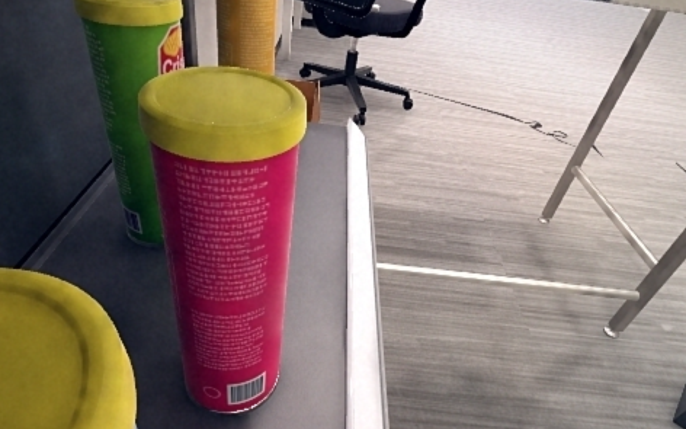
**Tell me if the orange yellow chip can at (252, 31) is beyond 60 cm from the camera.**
no

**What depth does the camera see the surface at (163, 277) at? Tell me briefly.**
37.4 cm, roughly.

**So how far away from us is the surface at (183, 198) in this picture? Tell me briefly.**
Estimated at 18.0 cm.

